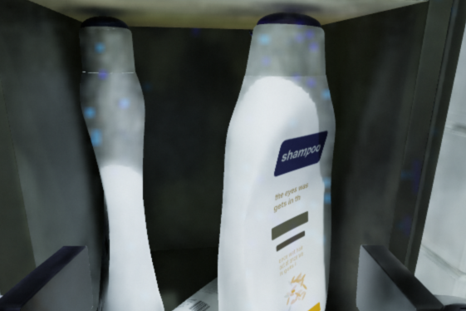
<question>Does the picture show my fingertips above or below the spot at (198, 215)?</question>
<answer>Below</answer>
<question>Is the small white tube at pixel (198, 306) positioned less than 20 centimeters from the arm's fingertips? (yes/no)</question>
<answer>Yes</answer>
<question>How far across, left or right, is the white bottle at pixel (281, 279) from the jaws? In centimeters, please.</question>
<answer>Right: 3.3 centimeters</answer>
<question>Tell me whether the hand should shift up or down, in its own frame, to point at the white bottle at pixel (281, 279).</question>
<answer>Down</answer>
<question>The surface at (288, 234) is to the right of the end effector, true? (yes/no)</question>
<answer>Yes</answer>
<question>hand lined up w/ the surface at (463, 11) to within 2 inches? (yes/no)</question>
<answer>No</answer>
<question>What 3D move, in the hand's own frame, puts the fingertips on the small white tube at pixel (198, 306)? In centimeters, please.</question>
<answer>Left: 2.3 centimeters, then down: 9.5 centimeters, then forward: 12.3 centimeters</answer>
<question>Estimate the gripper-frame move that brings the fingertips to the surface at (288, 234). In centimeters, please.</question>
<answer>Right: 3.9 centimeters, then down: 3.1 centimeters, then forward: 10.3 centimeters</answer>
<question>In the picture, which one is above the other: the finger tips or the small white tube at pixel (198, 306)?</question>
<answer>The finger tips</answer>
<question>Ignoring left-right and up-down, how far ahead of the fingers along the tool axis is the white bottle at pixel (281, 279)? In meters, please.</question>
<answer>Roughly 0.095 meters</answer>
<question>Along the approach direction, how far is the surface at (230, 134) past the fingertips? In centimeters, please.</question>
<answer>Roughly 8.0 centimeters</answer>
